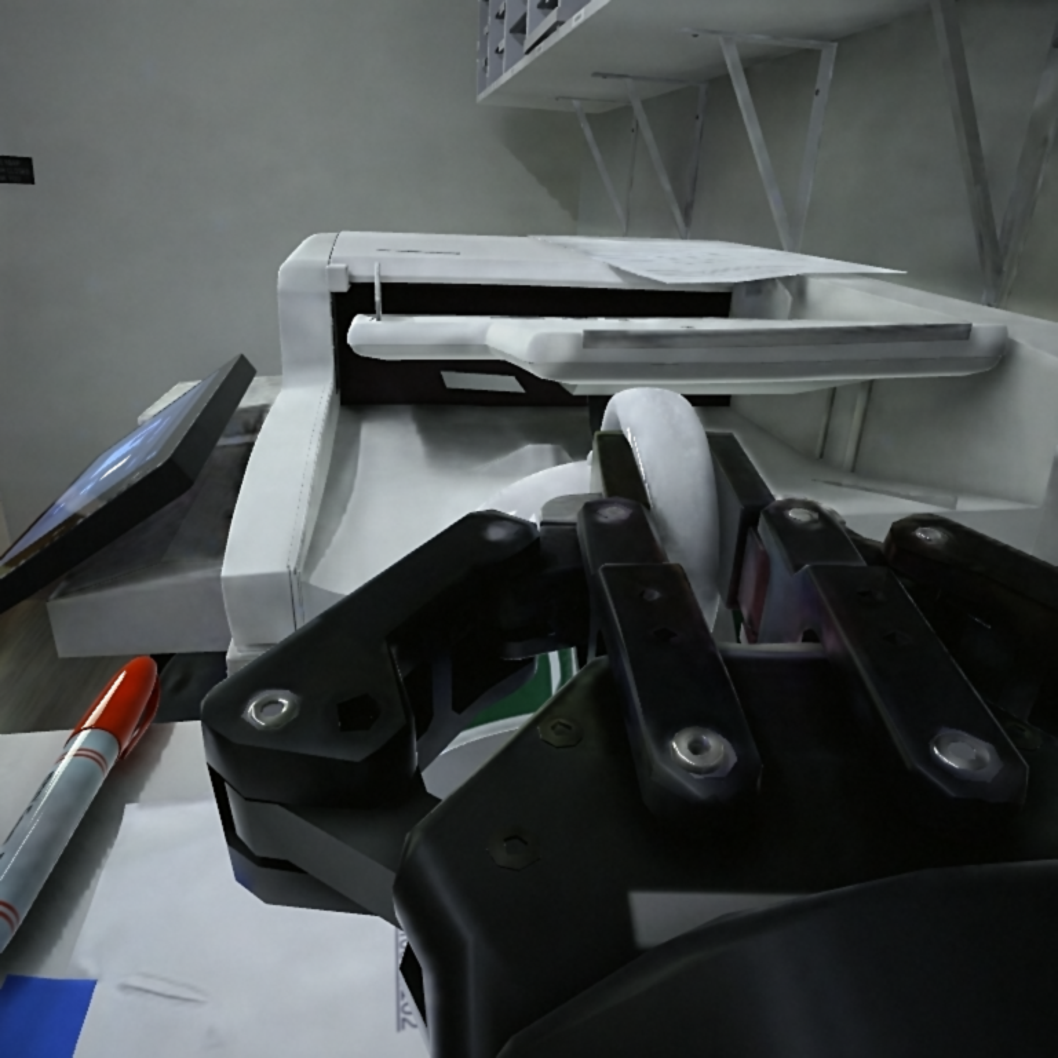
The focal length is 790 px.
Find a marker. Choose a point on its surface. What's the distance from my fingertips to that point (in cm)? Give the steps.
Where the fingertips would meet: pixel (659, 471), depth ≈ 17.4 cm
Marker: pixel (36, 852), depth ≈ 23.0 cm
Ahead = object depth − fingertip depth = 23.0 − 17.4 = 5.6 cm
Right of the fingertips ≈ -17.1 cm
Down from the fingertips ≈ 10.6 cm
Straight-line distance = √(ahead² + right² + down²) = √(5.6² + (-17.1)² + 10.6²) = 20.9 cm
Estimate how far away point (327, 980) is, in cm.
21.5
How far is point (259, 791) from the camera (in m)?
0.09
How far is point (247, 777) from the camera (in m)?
0.09
